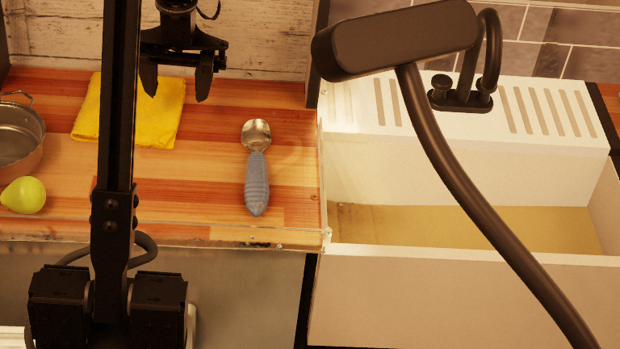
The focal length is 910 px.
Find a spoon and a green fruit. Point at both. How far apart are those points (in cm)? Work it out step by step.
Spoon: pixel (251, 140), depth ≈ 93.9 cm
Green fruit: pixel (23, 197), depth ≈ 81.4 cm
Offset across the image ≈ 20.3 cm
Depth offset = 93.9 - 81.4 = 12.5 cm
Distance = √(offset across the image² + depth offset²) = √(20.3² + 12.5²) = 23.8 cm
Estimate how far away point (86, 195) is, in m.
0.86
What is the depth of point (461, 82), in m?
0.99
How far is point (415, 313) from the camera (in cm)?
91.8
